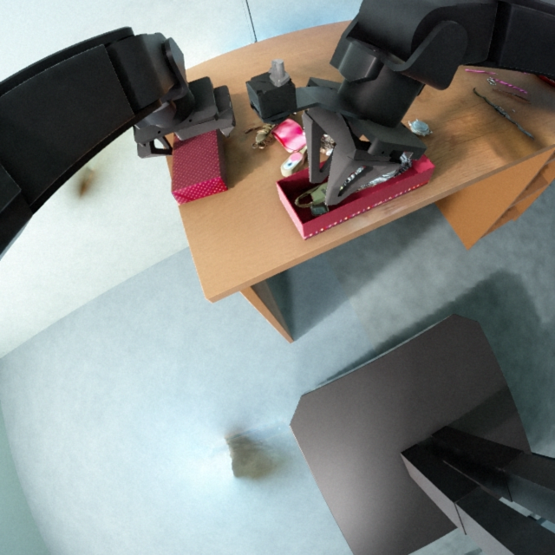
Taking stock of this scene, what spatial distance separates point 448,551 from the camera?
0.604 meters

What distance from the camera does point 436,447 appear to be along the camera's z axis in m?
0.586

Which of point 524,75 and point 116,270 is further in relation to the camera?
point 116,270

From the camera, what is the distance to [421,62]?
129 millimetres

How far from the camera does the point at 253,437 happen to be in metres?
0.900

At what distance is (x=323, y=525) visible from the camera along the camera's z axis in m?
0.748

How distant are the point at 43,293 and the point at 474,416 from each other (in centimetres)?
163.5

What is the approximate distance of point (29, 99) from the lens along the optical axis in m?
0.090

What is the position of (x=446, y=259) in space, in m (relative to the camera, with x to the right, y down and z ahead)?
(0.665, -0.070, 1.004)

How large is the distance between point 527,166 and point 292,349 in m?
0.956

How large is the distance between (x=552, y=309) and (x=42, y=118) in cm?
153.6

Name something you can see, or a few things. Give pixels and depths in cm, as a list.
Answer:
- pink pouch [294,135]: 35.8 cm

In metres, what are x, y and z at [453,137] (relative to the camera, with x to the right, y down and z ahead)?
(0.259, -0.205, 0.333)

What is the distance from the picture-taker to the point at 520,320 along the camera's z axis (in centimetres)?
86.6

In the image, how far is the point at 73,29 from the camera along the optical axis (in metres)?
0.316

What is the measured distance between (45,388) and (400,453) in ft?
5.224

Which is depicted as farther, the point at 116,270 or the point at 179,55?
the point at 116,270

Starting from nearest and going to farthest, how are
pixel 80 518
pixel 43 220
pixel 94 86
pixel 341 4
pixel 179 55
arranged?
pixel 94 86, pixel 179 55, pixel 341 4, pixel 43 220, pixel 80 518
